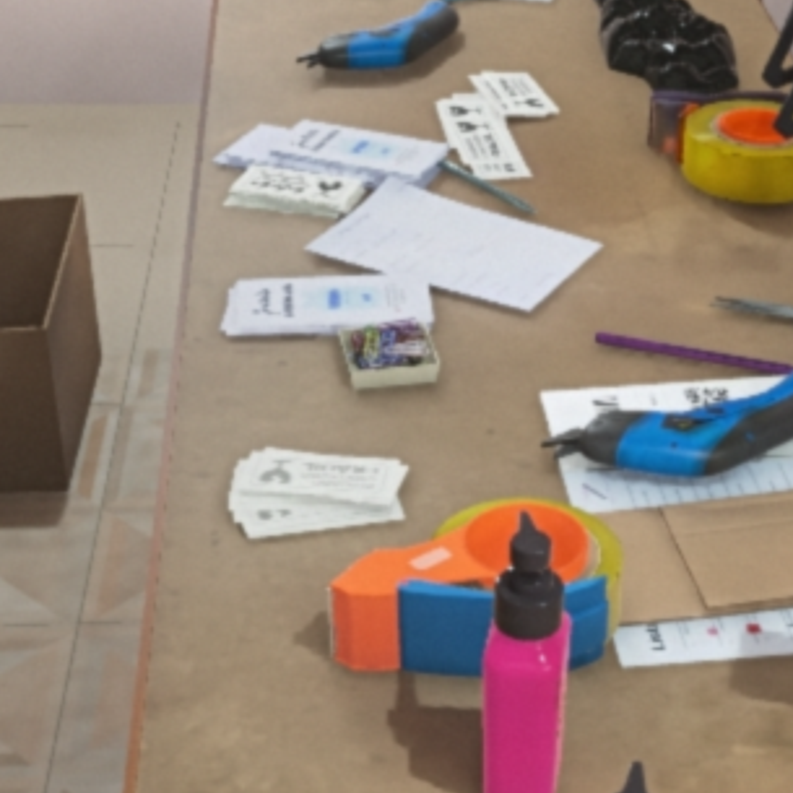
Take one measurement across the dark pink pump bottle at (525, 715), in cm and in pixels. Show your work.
True size ≈ 4.1 cm
Edge pixels: (483, 715), (564, 715)
Apparent size = 564 - 483 = 81 px
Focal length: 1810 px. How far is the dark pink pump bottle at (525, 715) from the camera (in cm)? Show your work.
Depth = focal length · true size / apparent size = 1810 · 4.1 / 81 = 91.6 cm
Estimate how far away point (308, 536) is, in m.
1.155
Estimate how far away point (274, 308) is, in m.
1.388
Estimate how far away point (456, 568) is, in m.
1.038
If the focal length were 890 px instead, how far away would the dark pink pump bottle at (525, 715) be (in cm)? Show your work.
Depth = focal length · true size / apparent size = 890 · 4.1 / 81 = 45.0 cm
